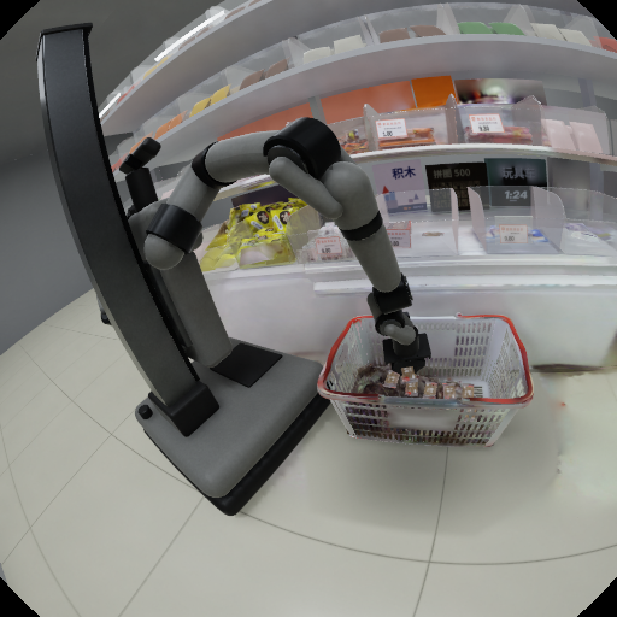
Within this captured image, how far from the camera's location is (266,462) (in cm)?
60.9

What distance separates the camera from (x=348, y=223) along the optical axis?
1.167 feet

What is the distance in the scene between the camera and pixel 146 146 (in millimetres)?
438

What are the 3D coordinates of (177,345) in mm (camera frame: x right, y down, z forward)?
(-308, 87, 612)

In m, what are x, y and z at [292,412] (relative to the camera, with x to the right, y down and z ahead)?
(-0.041, 0.260, 0.670)

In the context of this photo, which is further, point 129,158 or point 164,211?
point 129,158

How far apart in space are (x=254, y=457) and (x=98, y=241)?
0.568 m

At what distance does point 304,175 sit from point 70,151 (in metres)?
0.470

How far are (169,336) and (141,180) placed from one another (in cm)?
35.9

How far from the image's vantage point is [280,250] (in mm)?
864

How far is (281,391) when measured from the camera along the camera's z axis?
0.697 m

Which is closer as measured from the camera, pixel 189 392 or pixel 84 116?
pixel 84 116

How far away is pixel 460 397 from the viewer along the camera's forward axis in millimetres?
703

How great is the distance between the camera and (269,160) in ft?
1.087

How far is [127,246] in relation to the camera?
48.1 cm

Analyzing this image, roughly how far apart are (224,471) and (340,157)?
2.045 feet
